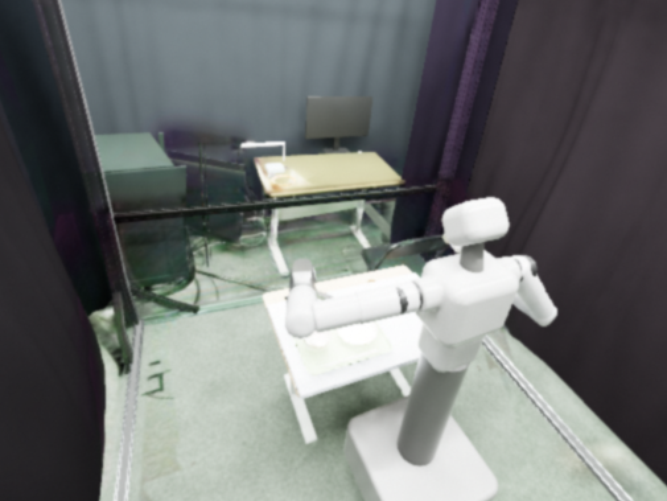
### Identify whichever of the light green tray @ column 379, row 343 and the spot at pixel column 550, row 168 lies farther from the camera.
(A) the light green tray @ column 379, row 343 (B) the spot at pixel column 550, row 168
B

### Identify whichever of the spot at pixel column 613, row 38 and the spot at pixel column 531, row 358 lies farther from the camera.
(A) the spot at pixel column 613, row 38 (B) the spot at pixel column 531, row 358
B

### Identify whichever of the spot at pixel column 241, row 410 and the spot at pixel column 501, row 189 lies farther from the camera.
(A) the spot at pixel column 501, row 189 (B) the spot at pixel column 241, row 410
A

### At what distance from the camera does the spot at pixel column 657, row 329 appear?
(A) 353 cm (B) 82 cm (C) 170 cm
C

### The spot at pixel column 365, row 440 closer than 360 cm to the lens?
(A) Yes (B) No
A

